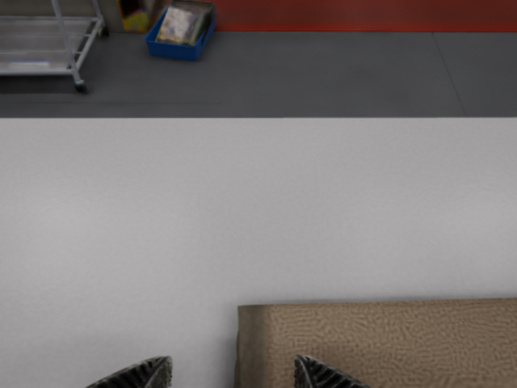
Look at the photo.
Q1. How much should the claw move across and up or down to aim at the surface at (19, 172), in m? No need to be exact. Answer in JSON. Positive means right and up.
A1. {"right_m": -0.13, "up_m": 0.04}

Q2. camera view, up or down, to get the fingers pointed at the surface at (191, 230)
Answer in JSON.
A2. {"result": "up"}

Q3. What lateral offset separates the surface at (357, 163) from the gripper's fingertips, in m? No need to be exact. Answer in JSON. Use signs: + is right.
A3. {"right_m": 0.07}

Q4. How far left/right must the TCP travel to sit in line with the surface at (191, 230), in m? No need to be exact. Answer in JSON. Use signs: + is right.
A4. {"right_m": -0.03}

